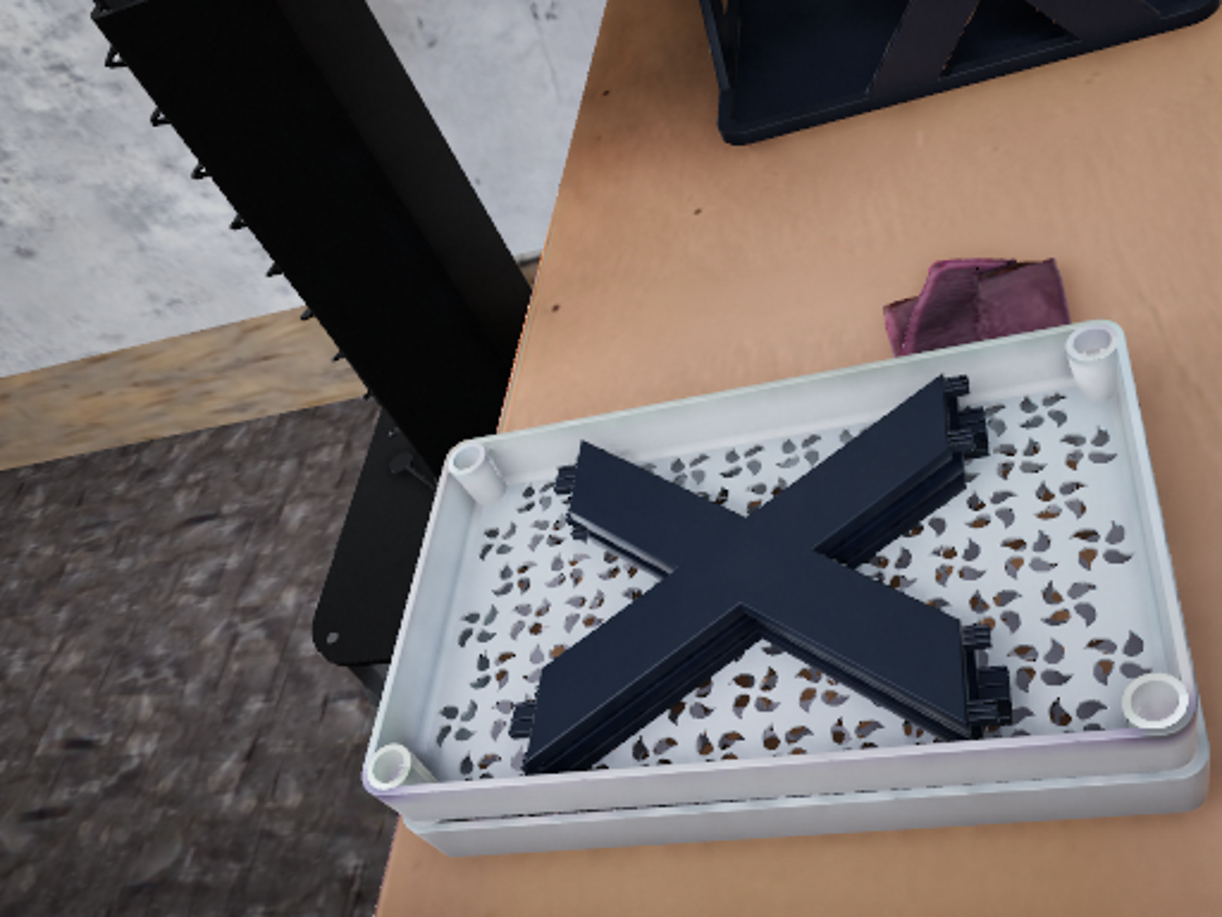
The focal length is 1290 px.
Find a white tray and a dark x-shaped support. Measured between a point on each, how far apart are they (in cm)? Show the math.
White tray: at (1094, 368), depth ≈ 47.6 cm
Dark x-shaped support: at (645, 698), depth ≈ 46.6 cm
Gap across the image ≈ 20.5 cm
Depth gap = 47.6 - 46.6 = 1.0 cm
Distance = sqrt(gap across the image^2 + depth gap^2) = sqrt(20.5^2 + 1.0^2) = 20.5 cm
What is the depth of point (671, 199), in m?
0.74
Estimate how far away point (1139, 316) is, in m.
0.55
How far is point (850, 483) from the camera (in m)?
0.48
